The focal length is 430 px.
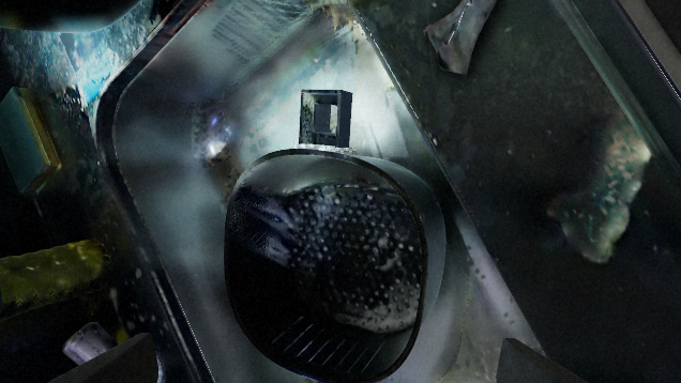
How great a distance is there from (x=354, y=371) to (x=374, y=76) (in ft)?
0.983

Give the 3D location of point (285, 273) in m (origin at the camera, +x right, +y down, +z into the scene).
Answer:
(-0.067, 0.099, 0.522)

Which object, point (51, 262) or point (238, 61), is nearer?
point (51, 262)

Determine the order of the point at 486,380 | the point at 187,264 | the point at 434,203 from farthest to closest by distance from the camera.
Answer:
the point at 187,264 → the point at 486,380 → the point at 434,203

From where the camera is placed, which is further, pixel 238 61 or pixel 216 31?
pixel 238 61

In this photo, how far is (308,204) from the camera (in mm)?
514

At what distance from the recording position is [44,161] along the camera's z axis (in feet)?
1.548

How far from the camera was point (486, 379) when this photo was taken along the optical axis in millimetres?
441

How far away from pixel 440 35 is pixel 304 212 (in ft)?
0.982

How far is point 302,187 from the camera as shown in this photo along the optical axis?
51.1 cm

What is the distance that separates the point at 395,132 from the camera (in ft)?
1.502

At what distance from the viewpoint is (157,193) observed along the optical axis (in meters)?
0.492

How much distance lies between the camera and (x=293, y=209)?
51.9 centimetres

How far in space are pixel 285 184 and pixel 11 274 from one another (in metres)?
0.266

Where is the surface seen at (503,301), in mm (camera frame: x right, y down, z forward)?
(160, 108, 424)

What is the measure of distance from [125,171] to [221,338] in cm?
21.0

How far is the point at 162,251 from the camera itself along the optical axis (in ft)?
1.516
